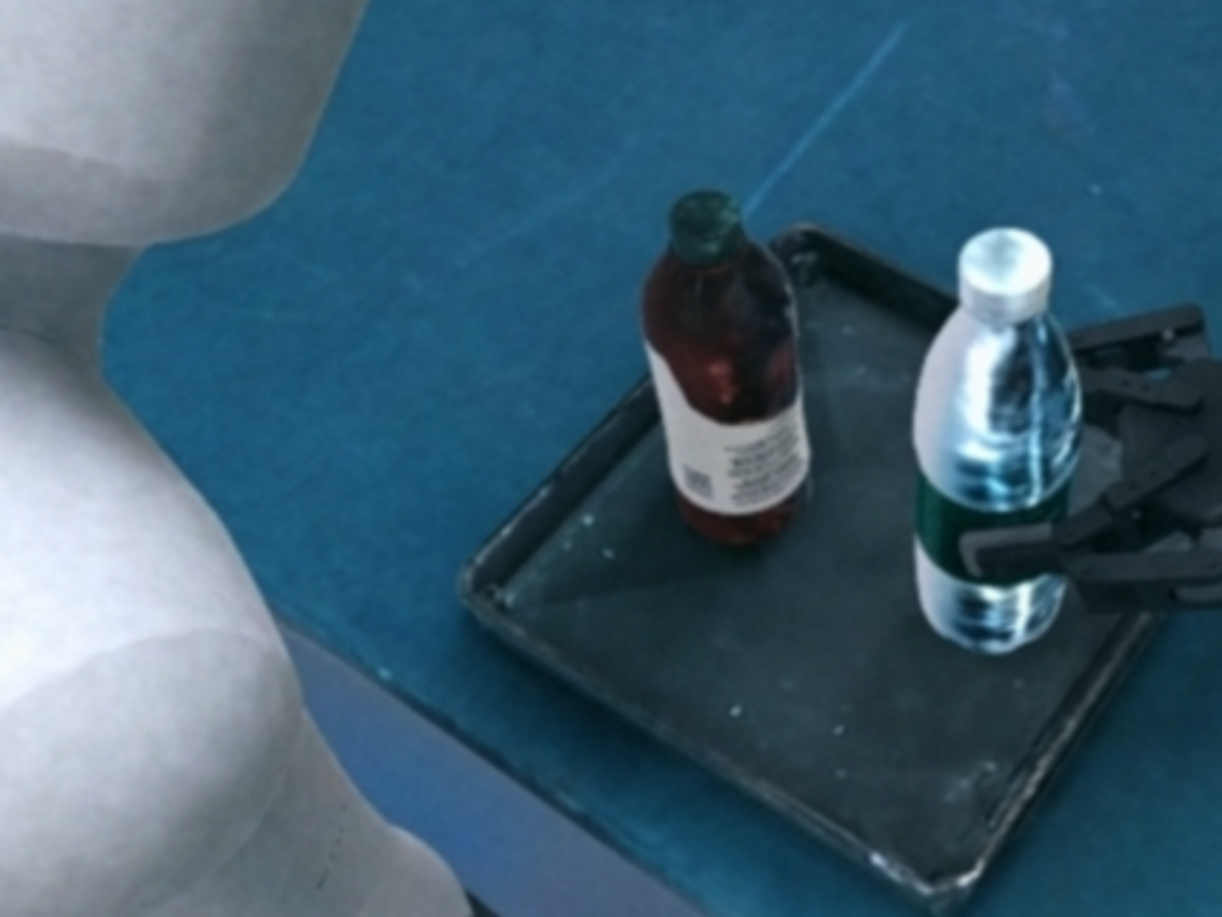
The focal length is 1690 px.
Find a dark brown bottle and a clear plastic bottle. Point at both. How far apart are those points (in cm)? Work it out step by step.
Dark brown bottle: pixel (746, 315), depth: about 69.9 cm
Clear plastic bottle: pixel (1029, 424), depth: about 62.9 cm
Difference in the image plane: about 12.0 cm
Depth difference = 69.9 - 62.9 = 7.0 cm
Total distance = sqrt(difference in the image plane^2 + depth difference^2) = sqrt(12.0^2 + 7.0^2) = 13.9 cm
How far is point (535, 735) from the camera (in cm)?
76.3
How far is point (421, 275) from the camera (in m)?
0.935
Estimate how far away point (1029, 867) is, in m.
0.718
